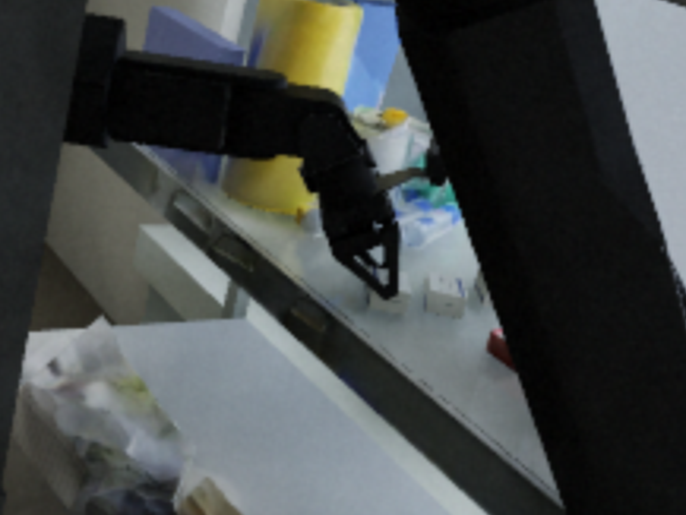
Of the two, the spot at pixel column 292, row 71 and the clear plastic bag at column 58, row 409, the farther is the clear plastic bag at column 58, row 409.
Comparing how far the spot at pixel column 425, row 225 and the spot at pixel column 90, row 424 are from the camera, the farther is the spot at pixel column 90, row 424.
The range from the camera to the spot at pixel column 109, row 109 is 3ft.
